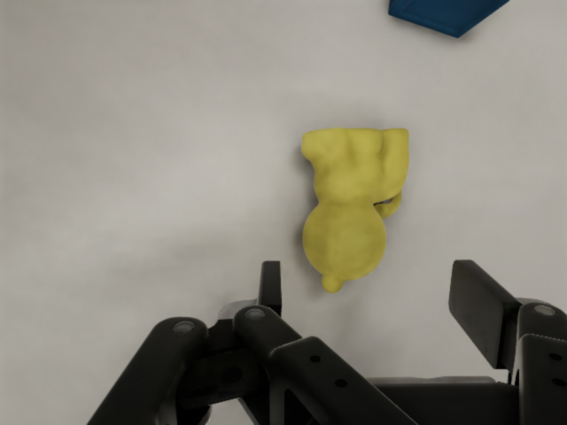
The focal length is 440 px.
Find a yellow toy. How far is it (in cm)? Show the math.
Position in the image: (382, 164)
Opposite edges: (355, 128), (355, 279)
Size in the image = 279 − 128 = 151 px
Physical size ≈ 7.7 cm
Distance = focal length × physical size ÷ size in the image = 440 × 7.7 ÷ 151 = 22.4 cm
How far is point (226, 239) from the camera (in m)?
0.234
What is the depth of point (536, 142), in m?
0.304
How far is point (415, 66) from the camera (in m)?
0.282
